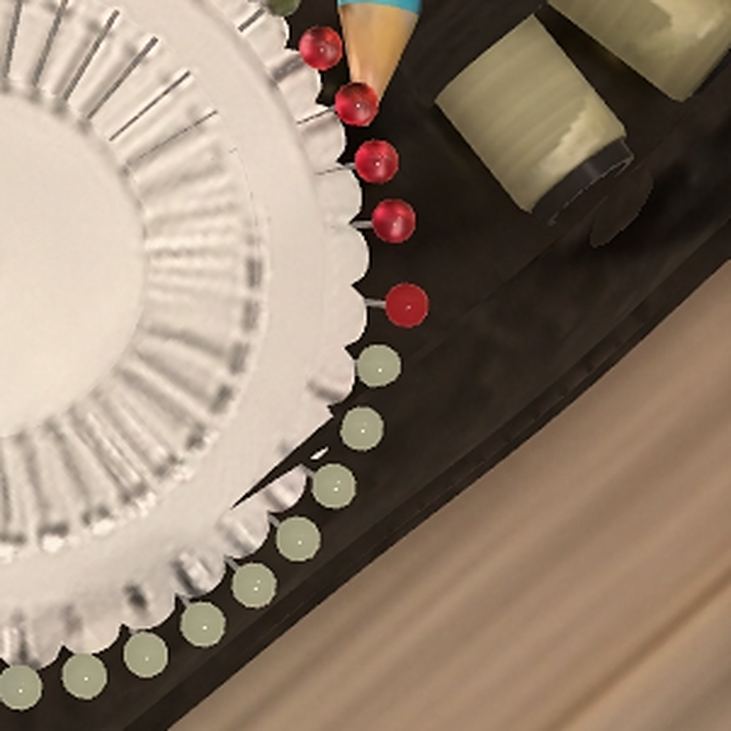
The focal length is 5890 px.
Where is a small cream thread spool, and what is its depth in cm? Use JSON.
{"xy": [523, 139], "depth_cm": 57.3}
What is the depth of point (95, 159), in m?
0.56
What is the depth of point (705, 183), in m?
0.57
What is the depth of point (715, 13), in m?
0.57
